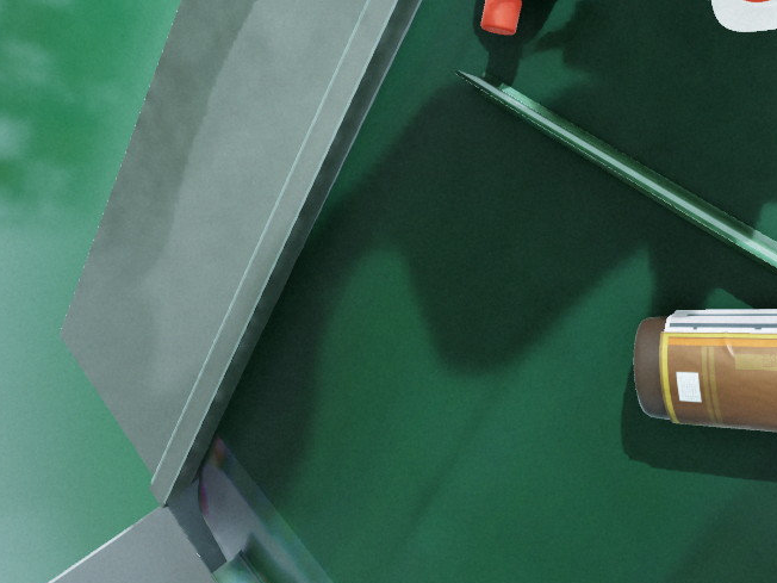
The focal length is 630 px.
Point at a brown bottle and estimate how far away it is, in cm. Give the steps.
Location: (744, 376)
Opposite edges: (769, 309), (769, 431)
Apparent size = 431 - 309 = 122 px
Real size ≈ 7.4 cm
Distance from the camera = focal length × real size / apparent size = 630 × 7.4 / 122 = 38.2 cm
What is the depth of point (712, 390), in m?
0.391
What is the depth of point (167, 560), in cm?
85.5
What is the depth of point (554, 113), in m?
0.525
